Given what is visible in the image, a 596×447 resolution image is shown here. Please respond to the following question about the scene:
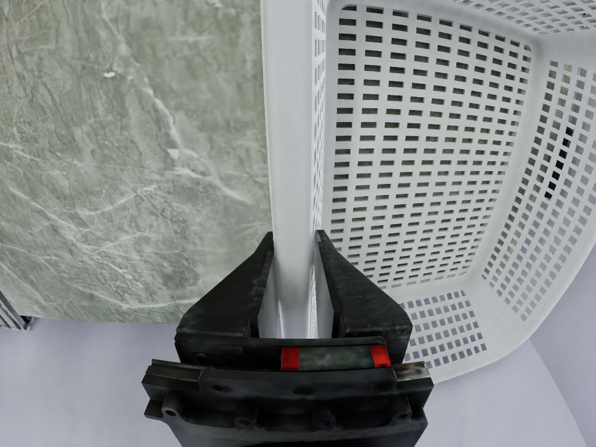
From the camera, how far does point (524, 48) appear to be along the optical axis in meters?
0.166

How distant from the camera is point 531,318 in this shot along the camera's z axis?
0.230 meters

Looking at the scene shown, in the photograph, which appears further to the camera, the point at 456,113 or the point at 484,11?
the point at 456,113

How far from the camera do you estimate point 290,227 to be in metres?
0.110

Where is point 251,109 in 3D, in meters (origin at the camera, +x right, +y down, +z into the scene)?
(-0.031, -0.075, 0.184)

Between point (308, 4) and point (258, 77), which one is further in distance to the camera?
point (258, 77)

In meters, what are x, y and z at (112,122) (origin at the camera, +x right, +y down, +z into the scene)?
(-0.131, -0.071, 0.171)

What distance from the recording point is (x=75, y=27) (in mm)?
126

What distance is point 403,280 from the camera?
0.295 m

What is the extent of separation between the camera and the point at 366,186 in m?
0.229

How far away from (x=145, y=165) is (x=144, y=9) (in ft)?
0.366

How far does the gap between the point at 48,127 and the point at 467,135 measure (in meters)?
0.333

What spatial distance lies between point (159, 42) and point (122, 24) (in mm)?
31

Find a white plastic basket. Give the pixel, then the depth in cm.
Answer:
(304,167), 9.7 cm

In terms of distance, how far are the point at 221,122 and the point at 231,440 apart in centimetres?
18.0

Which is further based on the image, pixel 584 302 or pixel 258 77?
pixel 584 302

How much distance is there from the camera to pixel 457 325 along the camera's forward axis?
10.90 inches

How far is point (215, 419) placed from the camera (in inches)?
2.54
